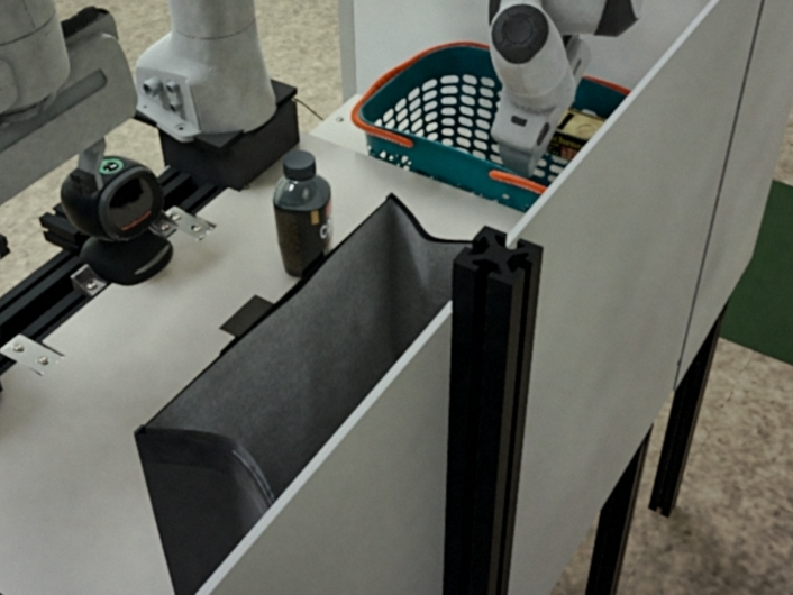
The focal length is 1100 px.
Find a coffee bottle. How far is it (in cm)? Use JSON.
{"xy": [307, 199], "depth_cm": 127.6}
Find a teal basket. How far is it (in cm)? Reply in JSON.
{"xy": [490, 185], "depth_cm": 144.6}
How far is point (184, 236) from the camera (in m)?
1.44
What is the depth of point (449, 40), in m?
1.75
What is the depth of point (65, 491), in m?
1.13
